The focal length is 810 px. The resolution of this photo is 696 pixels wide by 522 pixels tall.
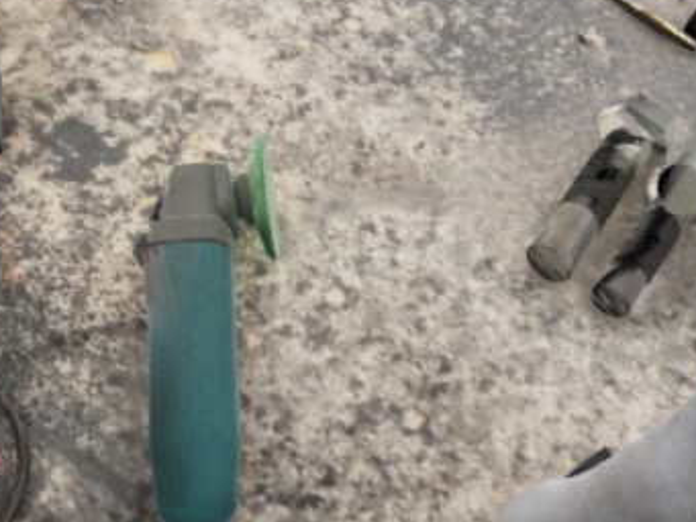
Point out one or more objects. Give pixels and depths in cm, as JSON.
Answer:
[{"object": "smaller steel bolt", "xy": [564, 235], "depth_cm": 70.4}, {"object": "teal angle grinder", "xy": [201, 439], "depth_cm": 54.6}]

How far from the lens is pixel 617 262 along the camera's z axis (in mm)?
720

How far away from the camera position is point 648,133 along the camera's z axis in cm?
76.4

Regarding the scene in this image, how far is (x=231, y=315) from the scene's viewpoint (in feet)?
2.004

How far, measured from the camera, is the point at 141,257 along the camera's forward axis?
635mm

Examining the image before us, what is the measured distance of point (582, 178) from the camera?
0.743 meters

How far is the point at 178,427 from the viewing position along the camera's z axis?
0.550 m

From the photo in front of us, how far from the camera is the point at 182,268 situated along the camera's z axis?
0.605 meters

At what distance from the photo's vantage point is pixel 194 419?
55.3 centimetres
